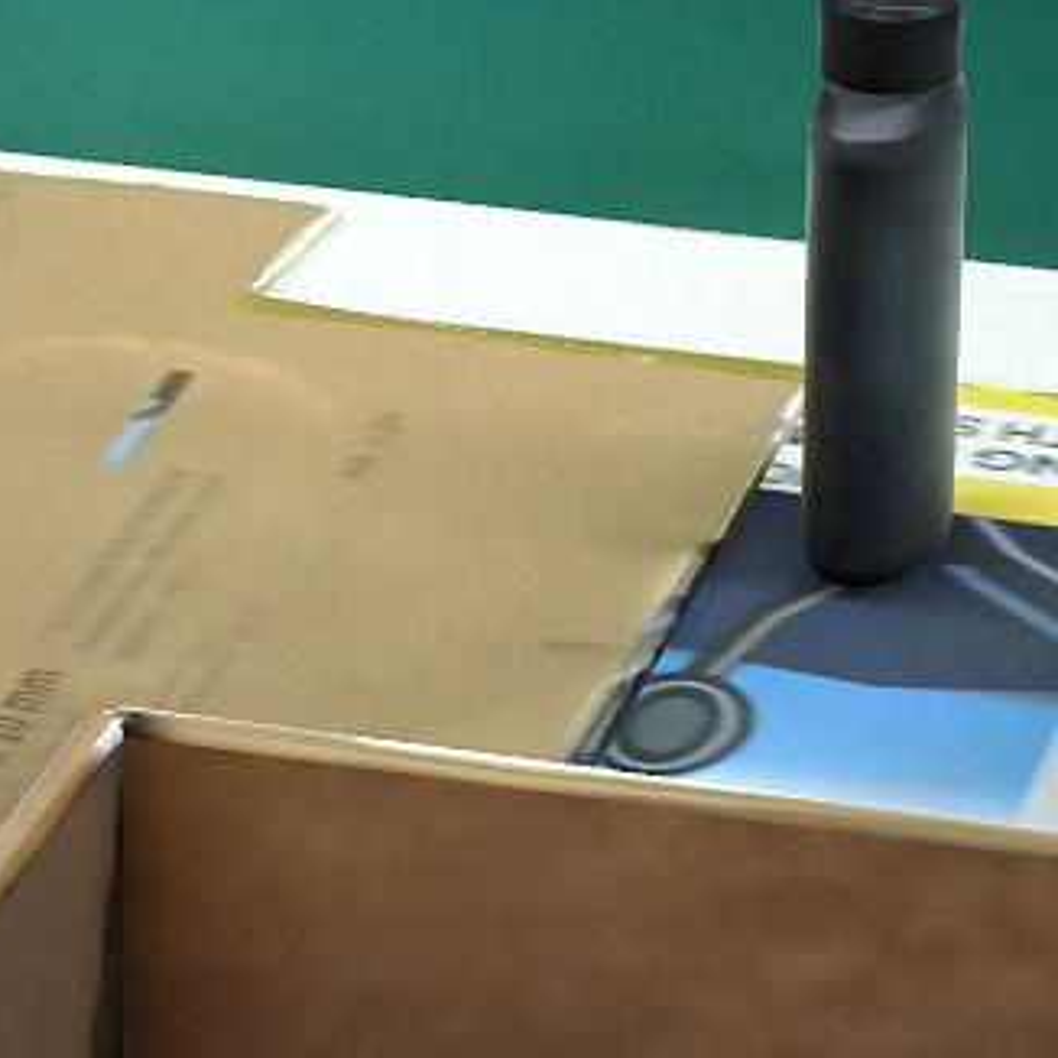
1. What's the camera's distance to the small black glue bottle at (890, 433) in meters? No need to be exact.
1.3 m.
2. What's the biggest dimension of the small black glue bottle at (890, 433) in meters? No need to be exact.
0.1 m.
